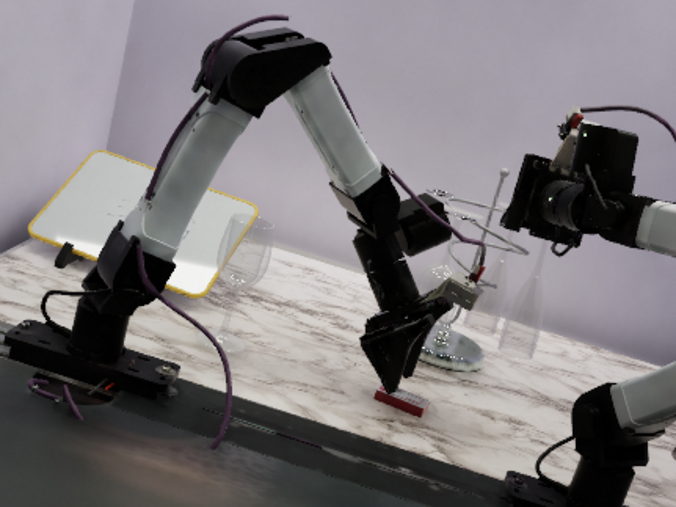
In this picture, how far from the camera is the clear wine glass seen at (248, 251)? around 1.34 metres
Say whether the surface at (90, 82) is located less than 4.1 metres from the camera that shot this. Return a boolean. true
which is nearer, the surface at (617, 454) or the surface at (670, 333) the surface at (617, 454)
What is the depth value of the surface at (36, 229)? around 1.54 metres
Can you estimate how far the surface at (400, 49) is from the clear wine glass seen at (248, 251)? around 0.69 metres
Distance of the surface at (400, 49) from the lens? around 1.87 metres
